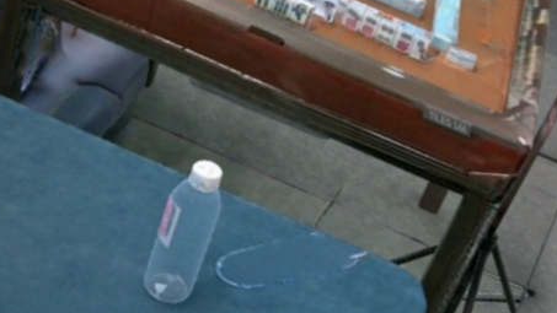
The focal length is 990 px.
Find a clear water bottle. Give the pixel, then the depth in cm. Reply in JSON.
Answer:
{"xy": [176, 252], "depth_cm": 102.5}

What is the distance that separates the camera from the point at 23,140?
1.22 meters

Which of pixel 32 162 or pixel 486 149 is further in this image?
pixel 486 149

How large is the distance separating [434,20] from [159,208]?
0.92m

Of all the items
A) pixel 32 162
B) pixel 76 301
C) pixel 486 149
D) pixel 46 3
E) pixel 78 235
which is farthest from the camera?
pixel 46 3

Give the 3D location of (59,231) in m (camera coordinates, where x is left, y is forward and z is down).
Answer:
(0.242, 1.110, 0.083)

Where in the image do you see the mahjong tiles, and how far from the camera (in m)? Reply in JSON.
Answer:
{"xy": [299, 17], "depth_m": 1.710}

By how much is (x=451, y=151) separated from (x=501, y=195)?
0.12 m

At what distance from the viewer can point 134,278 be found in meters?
1.09

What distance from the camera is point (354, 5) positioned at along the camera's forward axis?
5.812ft

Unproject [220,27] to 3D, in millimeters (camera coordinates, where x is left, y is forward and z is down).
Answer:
(98, 1685, -220)

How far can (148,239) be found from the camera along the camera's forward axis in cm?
114.3

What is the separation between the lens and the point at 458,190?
1776 mm

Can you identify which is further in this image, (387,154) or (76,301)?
(387,154)

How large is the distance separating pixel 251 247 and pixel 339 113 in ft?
1.83

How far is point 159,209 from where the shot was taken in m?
1.19

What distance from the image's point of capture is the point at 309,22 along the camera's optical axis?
1713 millimetres

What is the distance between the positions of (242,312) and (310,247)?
0.16m

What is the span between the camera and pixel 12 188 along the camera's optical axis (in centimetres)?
114.5
